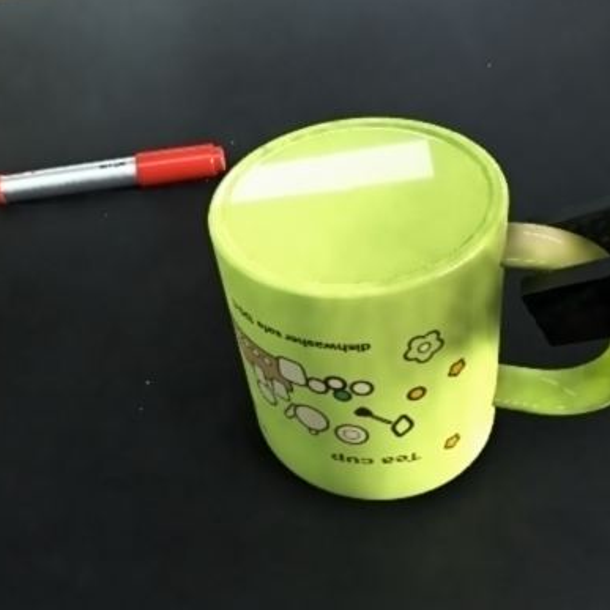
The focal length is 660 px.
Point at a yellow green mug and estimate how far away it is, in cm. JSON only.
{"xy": [377, 237], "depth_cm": 17.5}
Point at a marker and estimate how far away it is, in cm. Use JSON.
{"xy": [22, 186], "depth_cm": 38.0}
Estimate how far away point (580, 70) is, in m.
0.399
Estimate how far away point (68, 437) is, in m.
0.261
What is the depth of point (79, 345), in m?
0.297
